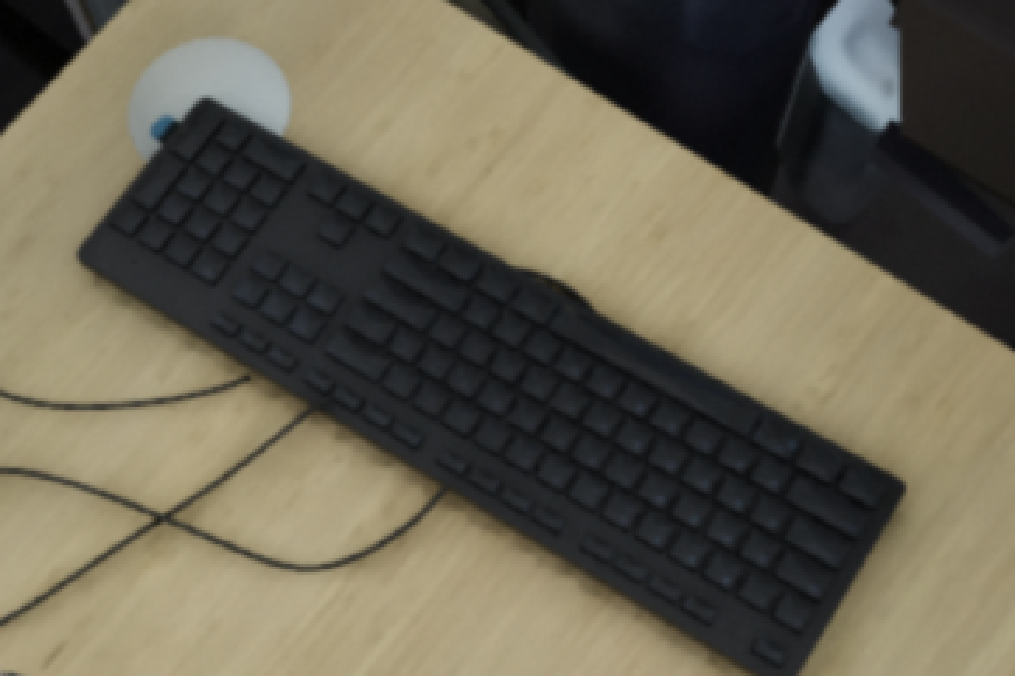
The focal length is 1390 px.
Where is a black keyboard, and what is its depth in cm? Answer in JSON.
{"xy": [421, 304], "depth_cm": 74.3}
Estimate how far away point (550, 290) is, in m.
0.743
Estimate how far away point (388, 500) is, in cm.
73.4
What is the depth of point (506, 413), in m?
0.721
